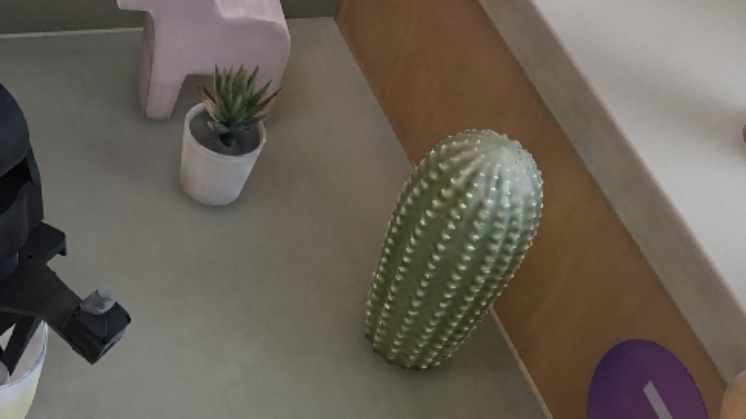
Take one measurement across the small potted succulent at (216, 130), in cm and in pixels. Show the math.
True size: about 6.0 cm
Endpoints: (184, 121), (262, 144)
Size in the image = sqrt((262 - 184)^2 + (144 - 121)^2) = 81 px
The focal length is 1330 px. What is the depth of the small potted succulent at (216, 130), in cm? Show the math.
Depth = focal length * true size / size in the image = 1330 * 6.0 / 81 = 98.5 cm
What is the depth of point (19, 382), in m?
0.765
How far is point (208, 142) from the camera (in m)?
0.969
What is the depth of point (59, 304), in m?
0.717
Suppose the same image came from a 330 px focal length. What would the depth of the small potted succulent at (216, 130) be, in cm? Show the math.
Depth = focal length * true size / size in the image = 330 * 6.0 / 81 = 24.4 cm
